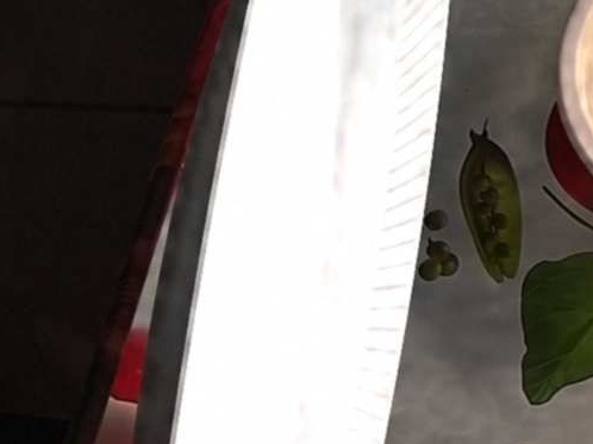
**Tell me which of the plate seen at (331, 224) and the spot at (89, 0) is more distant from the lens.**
The spot at (89, 0) is the farther one.

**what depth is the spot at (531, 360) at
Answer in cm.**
It's about 40.4cm away.

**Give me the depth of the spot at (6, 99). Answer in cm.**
Looks like 149.7cm.

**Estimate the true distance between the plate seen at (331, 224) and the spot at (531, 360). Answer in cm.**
18.3cm or so.

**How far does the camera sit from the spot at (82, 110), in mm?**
Close to 1463mm.

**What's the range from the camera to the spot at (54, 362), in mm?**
About 1285mm from the camera.

